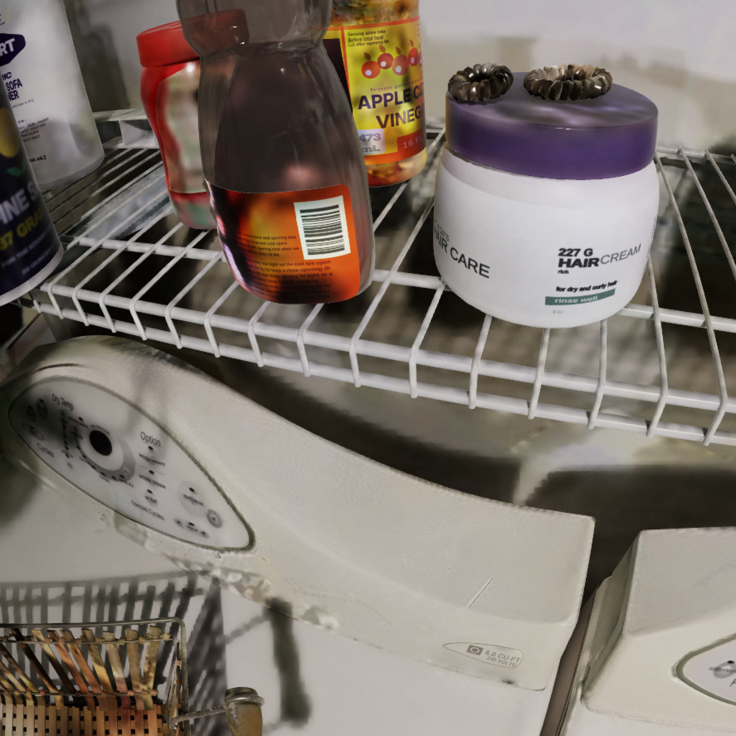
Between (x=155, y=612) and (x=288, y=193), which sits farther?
(x=155, y=612)

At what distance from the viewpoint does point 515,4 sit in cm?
36.0

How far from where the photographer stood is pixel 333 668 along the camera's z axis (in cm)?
40.3

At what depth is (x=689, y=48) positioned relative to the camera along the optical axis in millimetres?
329

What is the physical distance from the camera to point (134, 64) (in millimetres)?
513

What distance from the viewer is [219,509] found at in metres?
0.43

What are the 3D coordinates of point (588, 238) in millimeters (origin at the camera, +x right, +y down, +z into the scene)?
(80, -45, 178)

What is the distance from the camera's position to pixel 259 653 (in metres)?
0.41

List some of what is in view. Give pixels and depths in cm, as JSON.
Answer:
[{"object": "yellow capped bottle", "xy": [279, 57], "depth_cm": 16.8}, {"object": "white jar", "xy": [540, 270], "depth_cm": 19.0}]

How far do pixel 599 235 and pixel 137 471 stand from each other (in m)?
0.43

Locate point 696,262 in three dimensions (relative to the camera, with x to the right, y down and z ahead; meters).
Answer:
(0.329, -0.097, 0.459)

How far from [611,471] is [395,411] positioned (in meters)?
0.33

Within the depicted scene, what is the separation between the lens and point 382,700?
379mm

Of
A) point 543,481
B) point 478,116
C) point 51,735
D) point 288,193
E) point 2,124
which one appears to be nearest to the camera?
point 478,116

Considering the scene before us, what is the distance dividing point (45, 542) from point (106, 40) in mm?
583

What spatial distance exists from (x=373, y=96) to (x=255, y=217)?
0.12 meters

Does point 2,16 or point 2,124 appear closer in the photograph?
point 2,124

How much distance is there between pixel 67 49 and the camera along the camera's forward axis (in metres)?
0.35
